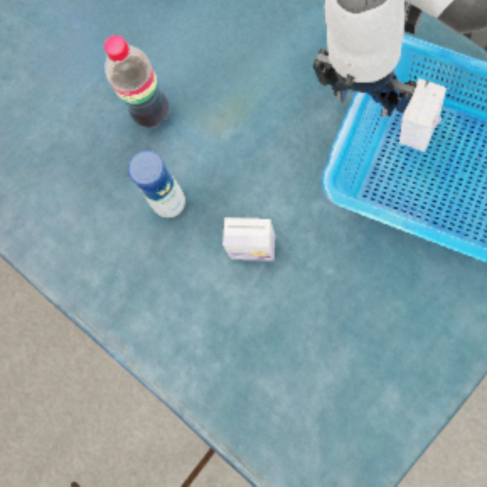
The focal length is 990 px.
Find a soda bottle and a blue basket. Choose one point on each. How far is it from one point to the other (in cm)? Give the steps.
Soda bottle: pixel (133, 81), depth ~ 134.4 cm
Blue basket: pixel (356, 118), depth ~ 137.4 cm
Offset across the image ~ 31.0 cm
Depth offset = 137.4 - 134.4 = 3.0 cm
Distance = sqrt(offset across the image**2 + depth offset**2) = sqrt(31.0**2 + 3.0**2) = 31.1 cm
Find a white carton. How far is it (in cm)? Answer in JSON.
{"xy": [412, 128], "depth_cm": 138.6}
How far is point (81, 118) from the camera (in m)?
1.534
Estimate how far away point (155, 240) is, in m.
1.470
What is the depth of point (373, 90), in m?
1.231
